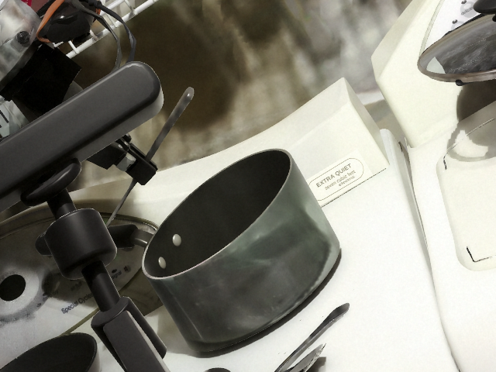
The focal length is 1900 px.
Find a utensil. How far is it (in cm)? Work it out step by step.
Pixel: (186, 97)
Endpoints: (144, 160), (192, 88)
Size in pixels = √((192 − 144)² + (160 − 88)²) = 87 px
Actual size ≈ 9.0 cm
Depth = focal length × actual size ÷ size in pixels = 1900 × 9.0 ÷ 87 = 196.6 cm
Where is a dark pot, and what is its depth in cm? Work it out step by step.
Pixel: (235, 261)
Endpoints: (156, 293), (321, 209)
Size in pixels = √((321 − 156)² + (293 − 209)²) = 185 px
Actual size ≈ 18.3 cm
Depth = focal length × actual size ÷ size in pixels = 1900 × 18.3 ÷ 185 = 187.9 cm
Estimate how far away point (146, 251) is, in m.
1.94
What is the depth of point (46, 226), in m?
2.12
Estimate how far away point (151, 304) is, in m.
2.09
